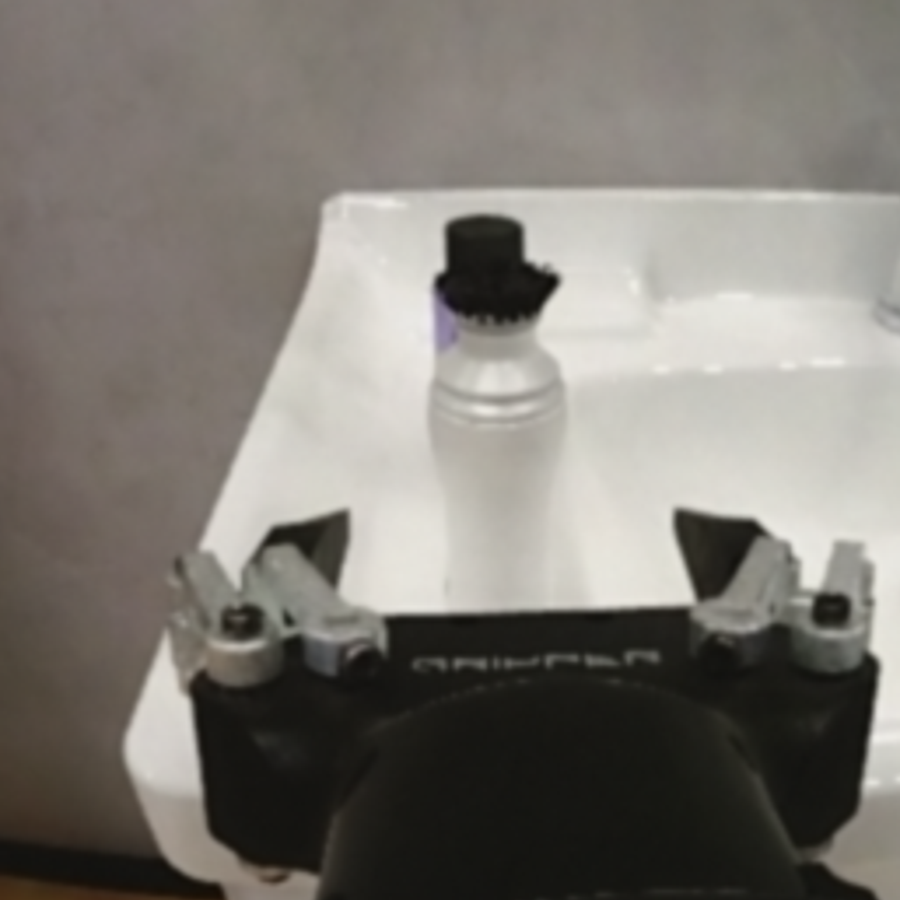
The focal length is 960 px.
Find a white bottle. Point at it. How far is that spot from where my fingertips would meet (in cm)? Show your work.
Where the fingertips would meet: at (513, 512), depth ~ 23.5 cm
White bottle: at (485, 439), depth ~ 26.1 cm
Forward = object depth - fingertip depth = 26.1 - 23.5 = 2.6 cm
Right of the fingertips ~ -0.7 cm
Down from the fingertips ~ -1.7 cm
Total distance = sqrt(forward**2 + right**2 + down**2) = sqrt(2.6**2 + (-0.7)**2 + (-1.7)**2) = 3.2 cm
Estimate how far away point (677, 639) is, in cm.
13.4
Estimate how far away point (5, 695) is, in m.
0.89
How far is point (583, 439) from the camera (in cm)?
51.5
